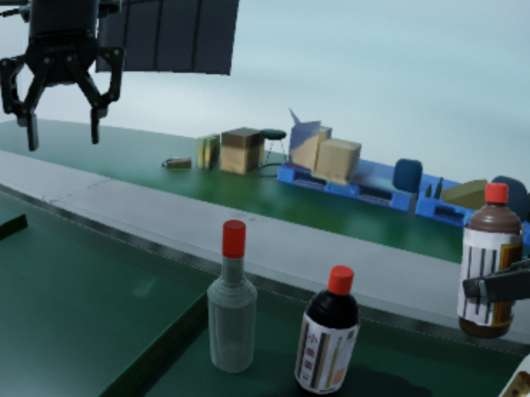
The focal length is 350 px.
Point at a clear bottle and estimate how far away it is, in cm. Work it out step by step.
Position in the image: (237, 313)
Edges: (208, 310), (255, 310)
Size in the image = 255 - 208 = 47 px
Physical size: about 6.3 cm
Depth = focal length * physical size / size in the image = 350 * 6.3 / 47 = 46.9 cm
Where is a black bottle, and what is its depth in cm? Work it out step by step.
Position in the image: (317, 352)
Edges: (300, 338), (352, 349)
Size in the image = sqrt((352 - 300)^2 + (349 - 338)^2) = 53 px
Physical size: about 7.0 cm
Depth = focal length * physical size / size in the image = 350 * 7.0 / 53 = 46.2 cm
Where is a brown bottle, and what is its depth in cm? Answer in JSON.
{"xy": [485, 239], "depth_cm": 35.0}
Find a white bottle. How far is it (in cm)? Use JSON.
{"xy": [529, 376], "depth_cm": 39.1}
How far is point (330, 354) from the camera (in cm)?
42.8
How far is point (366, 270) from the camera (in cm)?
80.6
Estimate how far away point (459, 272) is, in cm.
85.6
